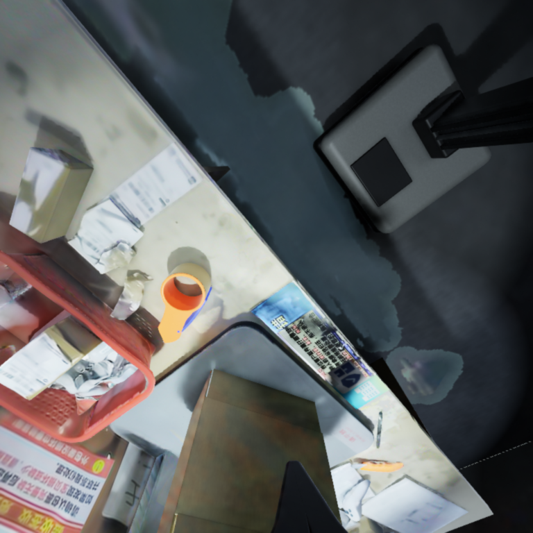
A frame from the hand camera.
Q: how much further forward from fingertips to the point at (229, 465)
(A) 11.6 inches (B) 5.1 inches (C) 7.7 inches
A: A
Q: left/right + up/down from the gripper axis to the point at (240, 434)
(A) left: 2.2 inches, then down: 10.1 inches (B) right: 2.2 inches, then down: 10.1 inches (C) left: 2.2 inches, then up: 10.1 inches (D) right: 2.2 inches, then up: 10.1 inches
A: A
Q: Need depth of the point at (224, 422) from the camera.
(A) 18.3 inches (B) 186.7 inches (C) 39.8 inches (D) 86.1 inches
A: A
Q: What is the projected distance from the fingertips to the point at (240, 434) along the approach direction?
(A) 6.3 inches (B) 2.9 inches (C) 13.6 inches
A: C
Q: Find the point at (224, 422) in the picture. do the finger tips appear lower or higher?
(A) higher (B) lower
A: B
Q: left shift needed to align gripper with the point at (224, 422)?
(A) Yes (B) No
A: A
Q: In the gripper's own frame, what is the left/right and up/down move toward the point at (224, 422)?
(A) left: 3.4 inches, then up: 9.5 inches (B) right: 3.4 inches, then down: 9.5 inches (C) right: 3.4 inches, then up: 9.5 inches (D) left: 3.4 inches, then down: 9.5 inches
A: D
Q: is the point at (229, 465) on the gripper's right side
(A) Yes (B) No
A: B
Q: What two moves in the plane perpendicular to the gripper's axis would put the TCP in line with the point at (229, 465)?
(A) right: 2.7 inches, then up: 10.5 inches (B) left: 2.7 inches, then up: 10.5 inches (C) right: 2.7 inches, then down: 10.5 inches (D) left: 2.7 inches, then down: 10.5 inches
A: D
